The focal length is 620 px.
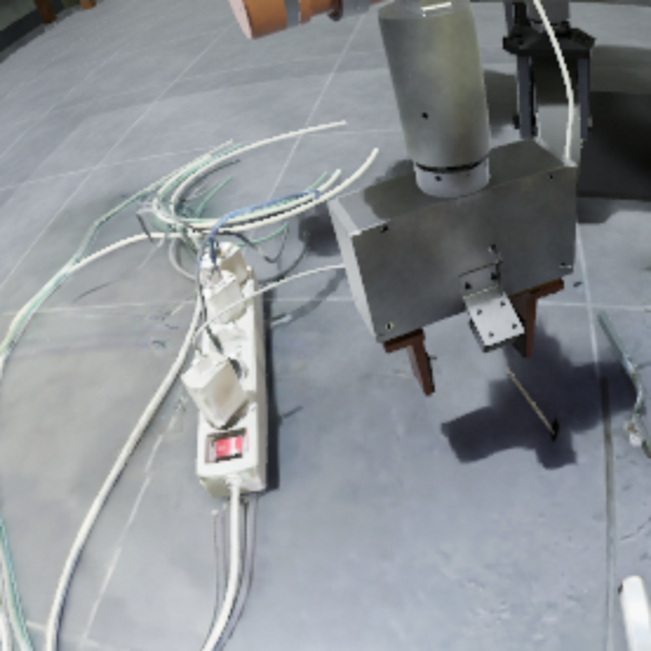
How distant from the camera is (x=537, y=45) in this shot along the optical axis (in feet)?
1.924

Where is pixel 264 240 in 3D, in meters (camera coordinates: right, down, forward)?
(-0.075, -0.107, 0.769)

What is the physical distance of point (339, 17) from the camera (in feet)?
0.873

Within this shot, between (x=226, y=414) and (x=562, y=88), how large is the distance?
0.473 metres

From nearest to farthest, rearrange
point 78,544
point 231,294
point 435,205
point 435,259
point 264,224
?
1. point 435,205
2. point 435,259
3. point 78,544
4. point 231,294
5. point 264,224

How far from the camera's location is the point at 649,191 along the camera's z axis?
702 mm

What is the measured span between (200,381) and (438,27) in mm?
321

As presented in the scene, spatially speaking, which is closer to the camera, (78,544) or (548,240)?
(548,240)

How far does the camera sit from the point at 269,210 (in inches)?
31.71

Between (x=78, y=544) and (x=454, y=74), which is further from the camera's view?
(x=78, y=544)

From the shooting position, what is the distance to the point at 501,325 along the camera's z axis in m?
0.366

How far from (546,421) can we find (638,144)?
522mm

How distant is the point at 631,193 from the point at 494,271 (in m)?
0.456

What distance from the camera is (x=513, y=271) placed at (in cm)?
37.7

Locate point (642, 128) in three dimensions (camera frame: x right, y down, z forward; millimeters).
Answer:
(473, -312, 823)

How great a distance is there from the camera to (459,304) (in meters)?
0.382

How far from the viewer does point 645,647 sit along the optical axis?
1.080 ft
